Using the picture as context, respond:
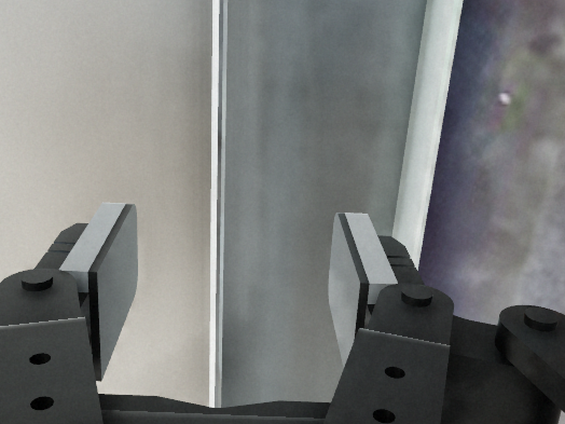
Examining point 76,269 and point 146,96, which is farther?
point 146,96

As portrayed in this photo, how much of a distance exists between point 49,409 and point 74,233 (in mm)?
73

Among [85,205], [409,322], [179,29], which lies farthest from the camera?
[85,205]

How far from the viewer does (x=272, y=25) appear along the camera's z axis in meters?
0.218

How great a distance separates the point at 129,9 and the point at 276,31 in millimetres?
49

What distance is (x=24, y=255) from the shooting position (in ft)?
0.719

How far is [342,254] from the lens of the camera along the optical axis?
14.4cm

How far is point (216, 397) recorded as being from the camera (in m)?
0.201

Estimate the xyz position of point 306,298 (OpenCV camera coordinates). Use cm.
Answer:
(0.9, 3.1, 25.4)

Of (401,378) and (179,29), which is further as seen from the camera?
(179,29)

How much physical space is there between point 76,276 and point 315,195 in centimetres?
12.8

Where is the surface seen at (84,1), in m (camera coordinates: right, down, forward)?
(-0.053, -0.056, 0.189)

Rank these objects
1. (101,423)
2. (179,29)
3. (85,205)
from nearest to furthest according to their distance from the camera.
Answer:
(101,423) → (179,29) → (85,205)

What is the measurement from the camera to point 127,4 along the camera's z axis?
0.188 m

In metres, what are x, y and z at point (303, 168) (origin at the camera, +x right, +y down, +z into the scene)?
(0.007, -0.014, 0.235)

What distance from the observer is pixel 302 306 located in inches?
10.06

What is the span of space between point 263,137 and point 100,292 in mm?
118

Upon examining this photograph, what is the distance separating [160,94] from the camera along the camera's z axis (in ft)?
0.648

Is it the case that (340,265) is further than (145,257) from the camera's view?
No

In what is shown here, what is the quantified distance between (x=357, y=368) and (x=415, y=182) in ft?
0.463

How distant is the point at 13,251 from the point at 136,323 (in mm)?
44

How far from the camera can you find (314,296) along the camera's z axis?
25.4 centimetres

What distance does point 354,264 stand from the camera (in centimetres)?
12.9
